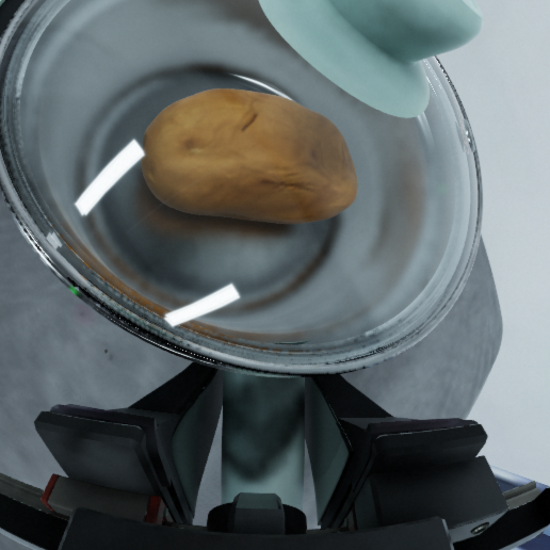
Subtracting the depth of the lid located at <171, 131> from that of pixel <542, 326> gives 38.6 cm.
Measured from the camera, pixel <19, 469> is 13.9 cm away.
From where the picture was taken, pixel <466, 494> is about 4.0 cm away.
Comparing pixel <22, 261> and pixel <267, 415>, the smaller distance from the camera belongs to pixel <267, 415>.
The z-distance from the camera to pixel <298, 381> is 8.6 cm.
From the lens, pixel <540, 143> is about 29.0 cm away.
